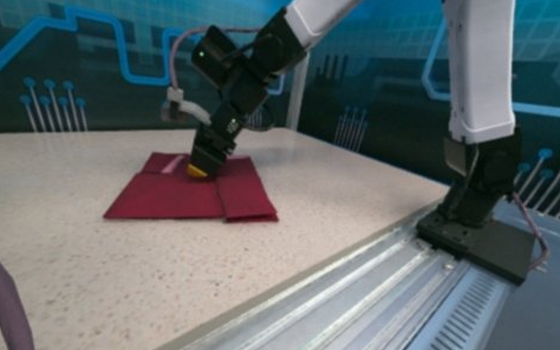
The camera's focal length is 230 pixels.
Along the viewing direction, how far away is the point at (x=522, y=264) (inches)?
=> 12.4 inches.
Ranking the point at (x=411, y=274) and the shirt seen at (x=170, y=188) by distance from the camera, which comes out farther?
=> The shirt seen at (x=170, y=188).
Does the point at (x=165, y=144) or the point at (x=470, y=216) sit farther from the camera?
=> The point at (x=165, y=144).
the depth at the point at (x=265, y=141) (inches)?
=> 31.9 inches.
